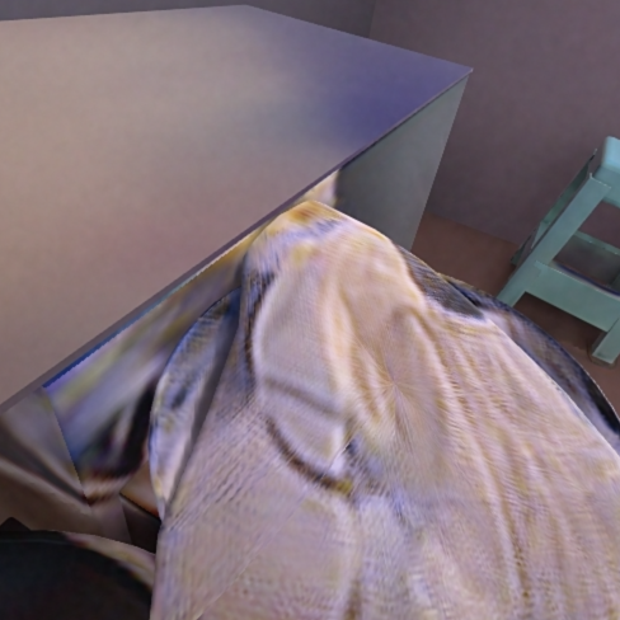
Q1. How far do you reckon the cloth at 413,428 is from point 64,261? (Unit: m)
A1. 0.192 metres.

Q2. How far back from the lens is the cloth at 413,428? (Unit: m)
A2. 0.209 metres.

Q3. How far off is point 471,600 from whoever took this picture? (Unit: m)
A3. 0.165 metres.

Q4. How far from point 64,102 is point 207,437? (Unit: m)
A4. 0.339 metres.

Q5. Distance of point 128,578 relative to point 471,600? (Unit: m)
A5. 0.180 metres.

